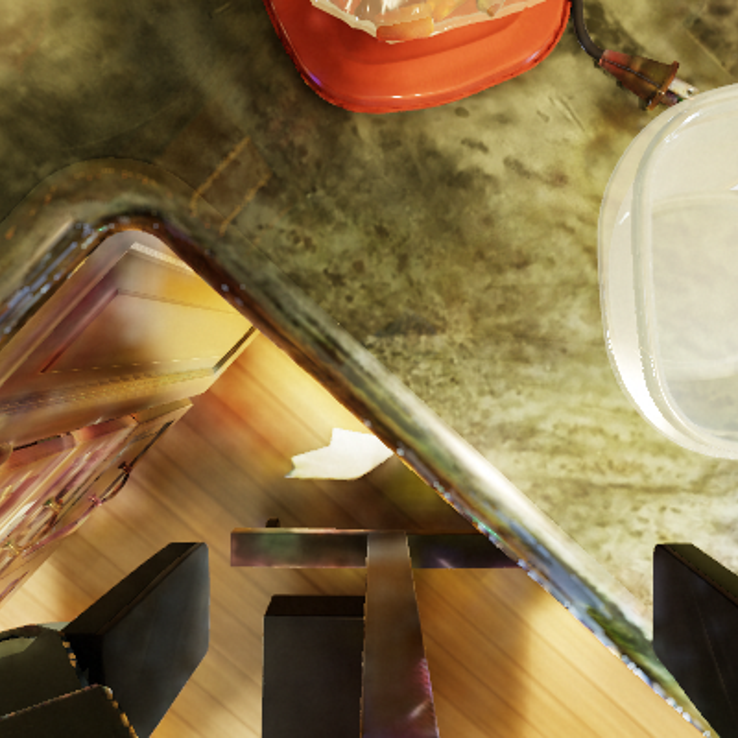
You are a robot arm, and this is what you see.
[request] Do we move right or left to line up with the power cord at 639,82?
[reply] Right, I think.
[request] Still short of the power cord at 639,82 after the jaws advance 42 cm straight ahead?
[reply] No
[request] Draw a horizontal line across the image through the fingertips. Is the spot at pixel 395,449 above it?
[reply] Yes.
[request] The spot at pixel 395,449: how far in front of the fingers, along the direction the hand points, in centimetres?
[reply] Something like 20.5 cm.
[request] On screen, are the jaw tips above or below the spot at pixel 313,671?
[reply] The jaw tips appear above the spot at pixel 313,671 in the photo.
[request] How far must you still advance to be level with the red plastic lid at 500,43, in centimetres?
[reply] Approximately 17.9 cm.
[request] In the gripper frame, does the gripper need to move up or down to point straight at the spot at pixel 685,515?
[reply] It's down in the gripper's frame.
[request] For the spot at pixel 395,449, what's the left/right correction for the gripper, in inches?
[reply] I'd say 0.5 in to the left.
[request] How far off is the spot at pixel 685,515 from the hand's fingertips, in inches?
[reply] 10.3 in, roughly.
